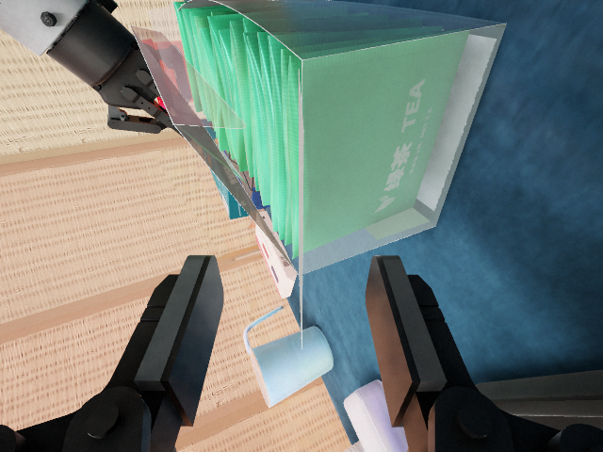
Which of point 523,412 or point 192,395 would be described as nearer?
point 192,395

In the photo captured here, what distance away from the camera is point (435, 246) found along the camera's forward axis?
0.193 m

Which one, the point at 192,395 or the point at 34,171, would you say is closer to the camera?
the point at 192,395

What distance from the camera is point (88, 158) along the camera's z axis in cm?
108.5

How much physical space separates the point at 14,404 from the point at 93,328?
247 mm

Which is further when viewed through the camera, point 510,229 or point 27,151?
point 27,151

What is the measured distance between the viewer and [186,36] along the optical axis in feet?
0.884

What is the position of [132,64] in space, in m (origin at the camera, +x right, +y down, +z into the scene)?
(-0.190, -0.181, 0.355)

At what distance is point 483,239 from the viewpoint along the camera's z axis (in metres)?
0.161

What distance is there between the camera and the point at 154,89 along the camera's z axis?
37.4 cm

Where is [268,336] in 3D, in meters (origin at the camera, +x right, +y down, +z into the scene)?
(-0.112, 0.371, 1.058)

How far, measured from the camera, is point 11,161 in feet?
3.313

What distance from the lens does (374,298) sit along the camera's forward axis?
0.089 meters

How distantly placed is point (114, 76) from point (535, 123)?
400 millimetres

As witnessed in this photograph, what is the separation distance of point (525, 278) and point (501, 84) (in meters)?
0.087

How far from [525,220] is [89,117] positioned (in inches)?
47.04

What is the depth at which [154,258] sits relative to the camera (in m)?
1.089
